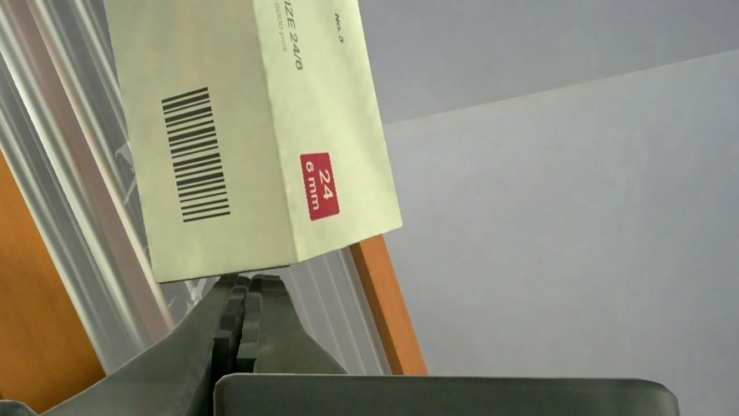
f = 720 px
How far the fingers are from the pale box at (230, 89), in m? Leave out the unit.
0.034

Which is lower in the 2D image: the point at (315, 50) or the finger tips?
The finger tips

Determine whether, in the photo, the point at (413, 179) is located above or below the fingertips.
Above

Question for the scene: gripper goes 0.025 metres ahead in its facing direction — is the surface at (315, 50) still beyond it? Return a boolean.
True

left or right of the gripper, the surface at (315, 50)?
right

